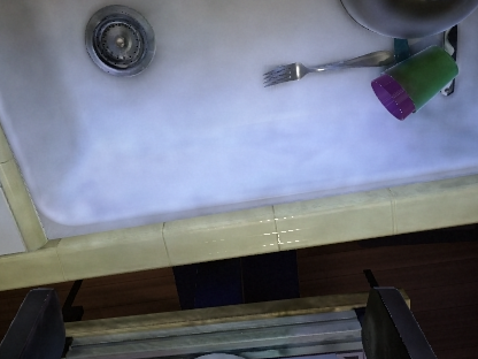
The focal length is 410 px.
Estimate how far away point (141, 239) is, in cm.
58.1
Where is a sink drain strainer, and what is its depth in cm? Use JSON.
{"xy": [113, 43], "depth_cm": 68.3}
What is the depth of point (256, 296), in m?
1.498
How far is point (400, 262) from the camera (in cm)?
170.8
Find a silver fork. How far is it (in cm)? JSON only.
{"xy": [297, 73], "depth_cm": 67.2}
